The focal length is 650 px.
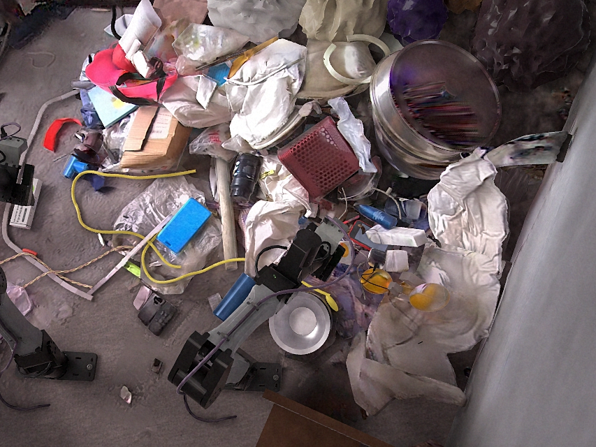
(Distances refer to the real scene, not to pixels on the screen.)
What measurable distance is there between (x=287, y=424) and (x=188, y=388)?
1.032 ft

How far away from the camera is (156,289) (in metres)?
1.643

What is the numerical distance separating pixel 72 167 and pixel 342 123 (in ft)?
2.443

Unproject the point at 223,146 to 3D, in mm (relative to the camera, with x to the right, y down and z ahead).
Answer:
(-195, -201, 1702)

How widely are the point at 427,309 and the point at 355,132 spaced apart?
0.445m

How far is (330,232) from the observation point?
1.419 metres

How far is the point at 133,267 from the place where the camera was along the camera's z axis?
168.3cm

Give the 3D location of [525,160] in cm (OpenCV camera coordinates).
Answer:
(49.5, -13.8, 143.2)

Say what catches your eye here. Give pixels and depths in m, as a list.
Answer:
- crumpled white sack [467, 258]: 1.578 m
- crumpled white bag [268, 116]: 1.650 m
- round metal pot [450, 86]: 1.475 m

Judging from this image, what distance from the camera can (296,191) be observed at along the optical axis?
164.5cm

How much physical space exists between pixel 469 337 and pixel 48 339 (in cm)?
97.9

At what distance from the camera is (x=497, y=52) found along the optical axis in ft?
5.072

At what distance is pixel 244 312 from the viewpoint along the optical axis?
1259mm

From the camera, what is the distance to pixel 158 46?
1.759m

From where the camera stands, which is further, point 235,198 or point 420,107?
point 235,198

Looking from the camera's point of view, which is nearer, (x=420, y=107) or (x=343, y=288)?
(x=420, y=107)

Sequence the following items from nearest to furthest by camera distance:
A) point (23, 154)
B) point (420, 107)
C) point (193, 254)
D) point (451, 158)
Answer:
1. point (420, 107)
2. point (451, 158)
3. point (193, 254)
4. point (23, 154)

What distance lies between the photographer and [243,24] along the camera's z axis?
167.6 centimetres
